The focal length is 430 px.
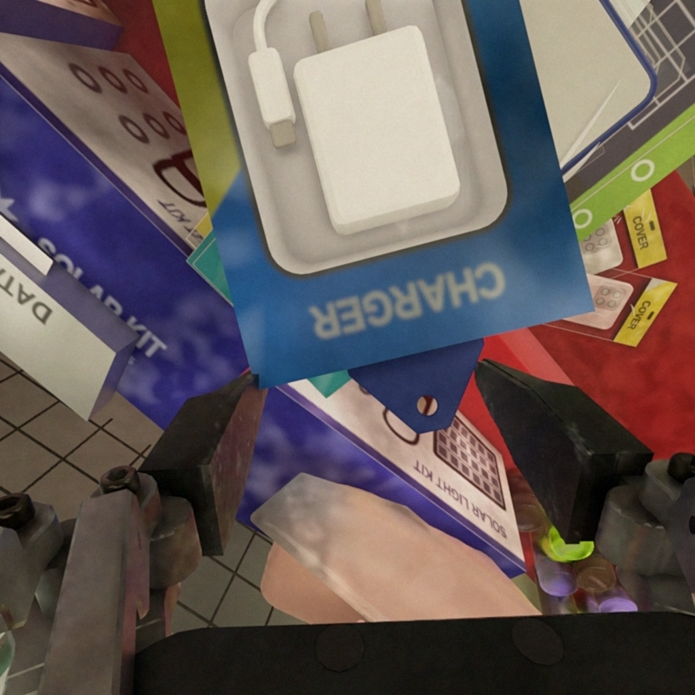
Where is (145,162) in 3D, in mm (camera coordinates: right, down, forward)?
(-142, -130, 299)

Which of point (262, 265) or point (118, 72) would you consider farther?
point (118, 72)

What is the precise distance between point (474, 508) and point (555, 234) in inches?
12.32

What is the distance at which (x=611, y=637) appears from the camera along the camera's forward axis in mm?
41

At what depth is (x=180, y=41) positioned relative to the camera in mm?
114

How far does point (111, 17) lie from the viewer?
385mm

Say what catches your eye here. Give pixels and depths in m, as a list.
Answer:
- data cable box (58,355): 0.280 m

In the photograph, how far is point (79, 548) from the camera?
0.149ft

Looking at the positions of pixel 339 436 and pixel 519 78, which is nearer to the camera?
pixel 519 78

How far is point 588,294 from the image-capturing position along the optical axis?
0.354 feet

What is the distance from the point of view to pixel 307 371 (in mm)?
115

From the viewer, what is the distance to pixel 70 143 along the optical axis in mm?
247

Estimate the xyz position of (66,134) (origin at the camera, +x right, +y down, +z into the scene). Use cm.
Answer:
(-16.4, -12.4, 24.8)

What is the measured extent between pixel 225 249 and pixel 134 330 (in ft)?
0.700

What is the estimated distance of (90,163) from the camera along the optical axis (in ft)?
0.819

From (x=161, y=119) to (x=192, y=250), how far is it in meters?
0.174

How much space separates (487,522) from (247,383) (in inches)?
13.06

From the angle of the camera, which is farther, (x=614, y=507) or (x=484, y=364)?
(x=484, y=364)
